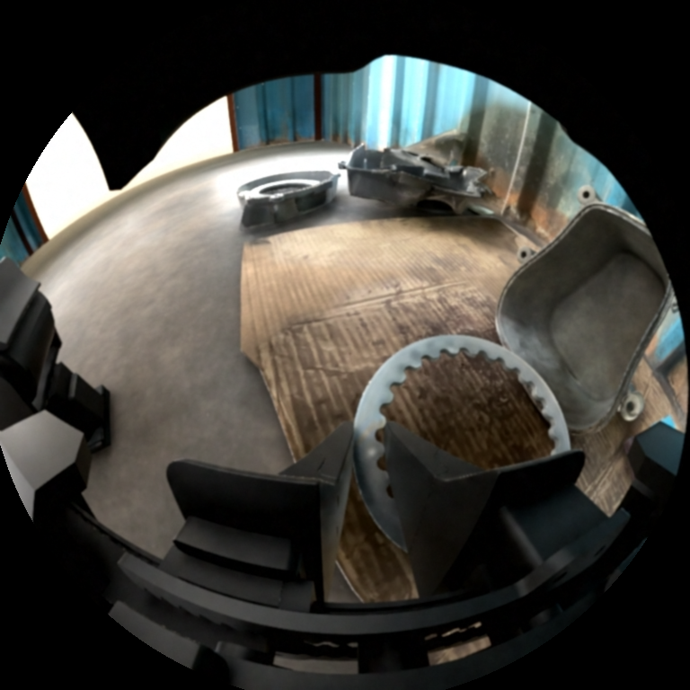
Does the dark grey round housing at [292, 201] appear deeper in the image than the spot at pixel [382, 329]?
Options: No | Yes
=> Yes
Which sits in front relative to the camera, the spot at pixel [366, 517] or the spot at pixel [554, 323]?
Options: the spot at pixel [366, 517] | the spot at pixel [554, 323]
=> the spot at pixel [366, 517]
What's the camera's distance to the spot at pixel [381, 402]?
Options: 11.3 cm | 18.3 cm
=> 11.3 cm
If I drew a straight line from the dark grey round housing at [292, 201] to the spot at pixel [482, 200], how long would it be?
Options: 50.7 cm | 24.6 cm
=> 50.7 cm
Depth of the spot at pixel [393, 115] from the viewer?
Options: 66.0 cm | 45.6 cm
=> 66.0 cm
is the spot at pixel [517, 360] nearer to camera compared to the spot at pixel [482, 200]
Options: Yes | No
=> Yes
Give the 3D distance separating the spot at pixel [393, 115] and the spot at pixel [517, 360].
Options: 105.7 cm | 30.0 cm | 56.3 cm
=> 105.7 cm
